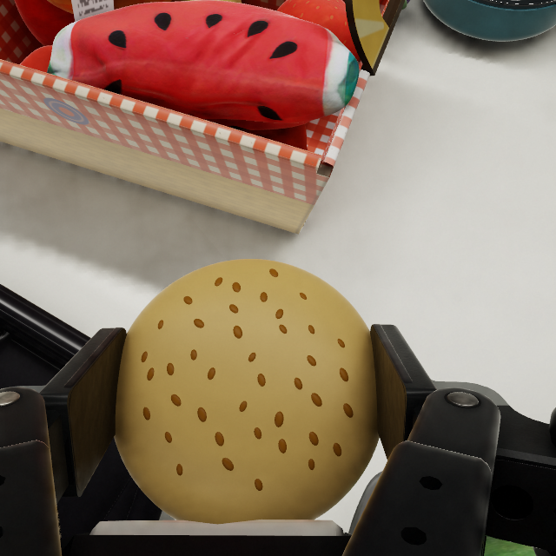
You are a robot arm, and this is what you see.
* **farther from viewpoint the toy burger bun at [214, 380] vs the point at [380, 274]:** The point at [380, 274].
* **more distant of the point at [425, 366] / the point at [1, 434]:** The point at [425, 366].
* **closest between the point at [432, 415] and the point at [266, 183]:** The point at [432, 415].
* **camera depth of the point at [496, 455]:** 3.1in.
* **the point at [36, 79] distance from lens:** 8.7in.
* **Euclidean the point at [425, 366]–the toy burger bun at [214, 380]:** 7.0in.
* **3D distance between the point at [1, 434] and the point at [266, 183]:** 7.0in.
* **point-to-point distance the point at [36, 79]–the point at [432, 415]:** 8.5in.
